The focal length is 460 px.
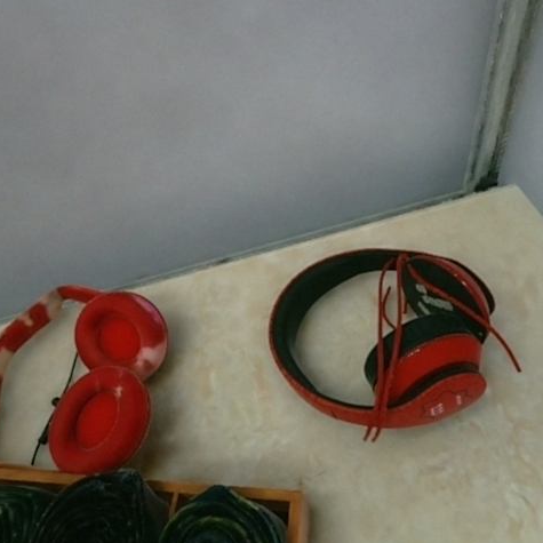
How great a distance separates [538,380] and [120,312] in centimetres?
36.7

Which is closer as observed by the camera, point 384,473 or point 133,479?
point 133,479

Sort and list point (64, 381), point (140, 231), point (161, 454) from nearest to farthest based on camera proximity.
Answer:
1. point (161, 454)
2. point (64, 381)
3. point (140, 231)

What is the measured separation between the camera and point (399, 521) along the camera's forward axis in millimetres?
341

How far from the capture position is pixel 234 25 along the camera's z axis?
38.8cm

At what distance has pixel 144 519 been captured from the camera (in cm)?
30.9

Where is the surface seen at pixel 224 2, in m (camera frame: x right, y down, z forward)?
(-0.038, -0.217, 0.373)

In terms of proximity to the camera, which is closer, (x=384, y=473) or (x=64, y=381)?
(x=384, y=473)

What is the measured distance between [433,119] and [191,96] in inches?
10.34

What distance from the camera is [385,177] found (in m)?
0.556

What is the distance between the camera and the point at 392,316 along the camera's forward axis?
1.448 feet

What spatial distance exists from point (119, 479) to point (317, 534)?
0.150 metres

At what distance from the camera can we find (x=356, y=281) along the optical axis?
1.550 feet

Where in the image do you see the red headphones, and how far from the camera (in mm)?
(100, 424), 387 mm

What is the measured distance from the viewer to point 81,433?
15.40 inches

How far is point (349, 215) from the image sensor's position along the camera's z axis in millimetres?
595

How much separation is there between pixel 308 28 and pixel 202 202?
0.713ft

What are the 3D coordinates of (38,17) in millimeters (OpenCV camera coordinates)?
(-178, -194, 358)
